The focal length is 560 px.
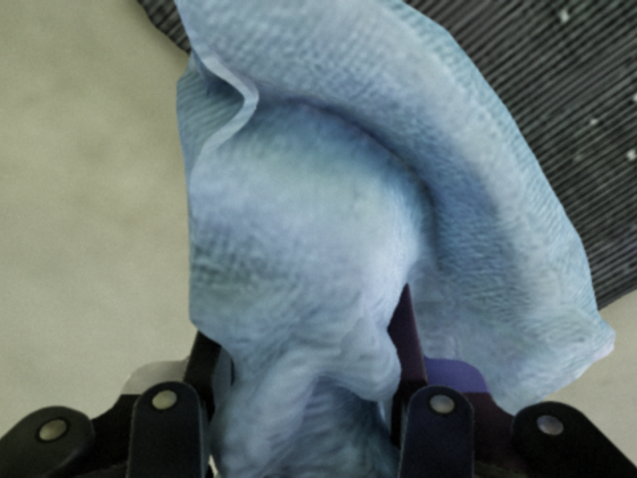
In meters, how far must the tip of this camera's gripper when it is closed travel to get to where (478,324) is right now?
0.04

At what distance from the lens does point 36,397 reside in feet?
0.86

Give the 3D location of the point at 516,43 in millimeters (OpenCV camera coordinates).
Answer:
(63, -62, 174)

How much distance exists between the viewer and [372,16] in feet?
0.34

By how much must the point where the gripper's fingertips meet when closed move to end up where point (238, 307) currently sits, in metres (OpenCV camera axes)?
(-0.014, -0.005, -0.039)

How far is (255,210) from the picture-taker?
0.353 ft

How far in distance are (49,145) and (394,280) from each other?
0.14m

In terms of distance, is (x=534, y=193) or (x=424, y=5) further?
(x=424, y=5)

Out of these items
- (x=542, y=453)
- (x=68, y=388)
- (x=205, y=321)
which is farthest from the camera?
(x=68, y=388)

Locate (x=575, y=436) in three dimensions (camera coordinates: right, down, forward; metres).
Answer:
(0.044, 0.034, 0.094)

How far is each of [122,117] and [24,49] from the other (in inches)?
1.41

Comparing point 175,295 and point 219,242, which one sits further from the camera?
point 175,295

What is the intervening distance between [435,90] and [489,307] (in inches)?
2.55

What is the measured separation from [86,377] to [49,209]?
86mm

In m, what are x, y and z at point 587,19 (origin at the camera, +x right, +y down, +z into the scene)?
(0.083, -0.068, 0.170)

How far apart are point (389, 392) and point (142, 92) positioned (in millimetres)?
135

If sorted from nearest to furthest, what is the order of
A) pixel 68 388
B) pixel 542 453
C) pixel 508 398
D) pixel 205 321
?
pixel 542 453, pixel 205 321, pixel 508 398, pixel 68 388

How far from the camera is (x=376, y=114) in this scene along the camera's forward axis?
0.366 feet

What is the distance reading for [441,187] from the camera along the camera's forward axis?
12.6cm

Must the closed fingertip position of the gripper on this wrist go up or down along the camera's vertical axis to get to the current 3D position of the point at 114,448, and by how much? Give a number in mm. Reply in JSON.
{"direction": "down", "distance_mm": 19}

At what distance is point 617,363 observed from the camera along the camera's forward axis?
0.24 metres

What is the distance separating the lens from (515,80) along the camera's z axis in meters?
0.18

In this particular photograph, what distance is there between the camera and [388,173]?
12.6cm

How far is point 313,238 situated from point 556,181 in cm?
12.6

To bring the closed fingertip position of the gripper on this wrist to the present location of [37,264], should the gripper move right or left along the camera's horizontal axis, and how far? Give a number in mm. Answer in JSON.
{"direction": "left", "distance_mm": 111}

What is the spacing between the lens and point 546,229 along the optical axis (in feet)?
0.42
